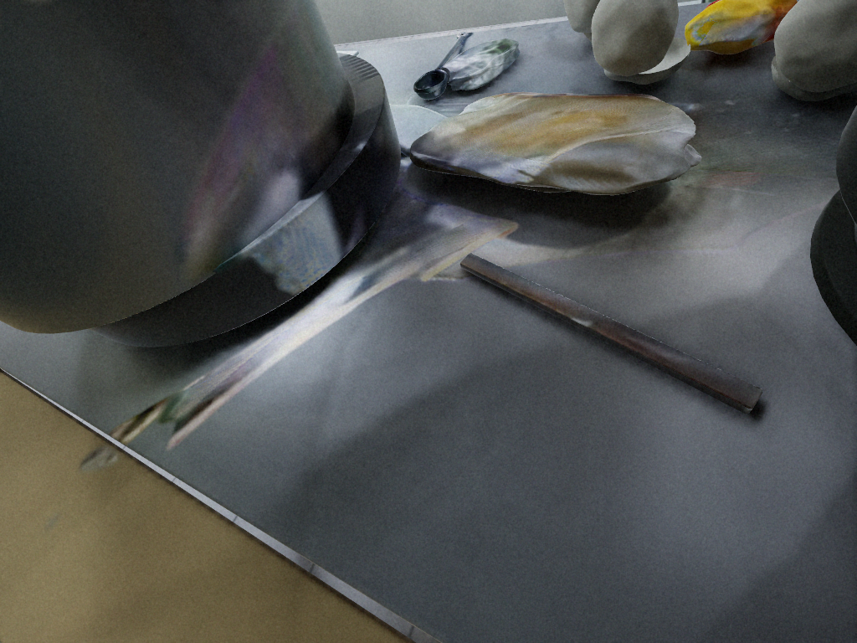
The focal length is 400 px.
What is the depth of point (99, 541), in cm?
30.7
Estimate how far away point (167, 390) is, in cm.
36.1
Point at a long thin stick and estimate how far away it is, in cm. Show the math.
Location: (636, 346)
Endpoints: (465, 257), (756, 402)
Span in the image = √((756 − 465)² + (402 − 257)²) = 325 px
Actual span ≈ 21.5 cm
Distance from the camera = focal length × actual span / span in the image = 400 × 21.5 / 325 = 26.5 cm
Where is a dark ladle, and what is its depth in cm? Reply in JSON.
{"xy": [438, 79], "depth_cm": 54.2}
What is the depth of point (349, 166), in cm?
32.9
